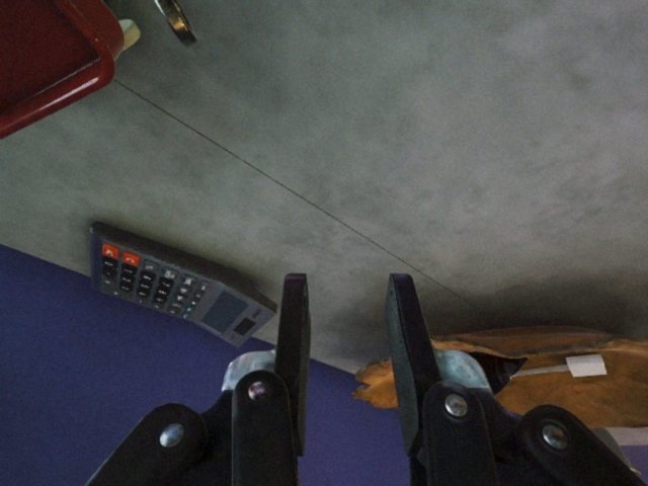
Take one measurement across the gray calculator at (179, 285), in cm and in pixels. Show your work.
Real span: about 14.0 cm
Edge pixels: (90, 249), (268, 321)
Span in the image = sqrt((268 - 90)^2 + (321 - 249)^2) = 192 px
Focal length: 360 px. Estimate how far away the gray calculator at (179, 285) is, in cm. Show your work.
Depth = focal length * real span / span in the image = 360 * 14.0 / 192 = 26.2 cm
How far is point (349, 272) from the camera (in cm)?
26.9
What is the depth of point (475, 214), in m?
0.203
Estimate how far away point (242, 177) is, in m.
0.199
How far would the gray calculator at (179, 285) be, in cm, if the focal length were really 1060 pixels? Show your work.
Depth = focal length * real span / span in the image = 1060 * 14.0 / 192 = 77.3 cm
